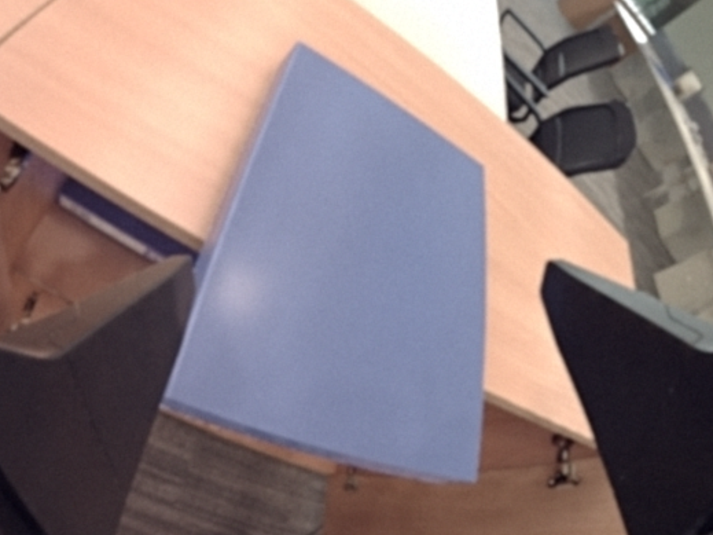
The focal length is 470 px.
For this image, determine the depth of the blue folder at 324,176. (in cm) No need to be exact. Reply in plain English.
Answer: Roughly 34 cm from the viewpoint.
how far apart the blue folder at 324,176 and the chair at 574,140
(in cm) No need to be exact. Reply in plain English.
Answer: Somewhere around 140 cm.
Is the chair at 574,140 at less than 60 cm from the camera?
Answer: No.
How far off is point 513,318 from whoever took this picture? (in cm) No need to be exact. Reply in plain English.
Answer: Roughly 48 cm.
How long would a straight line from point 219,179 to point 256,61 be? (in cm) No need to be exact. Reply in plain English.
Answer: My estimate is 14 cm.
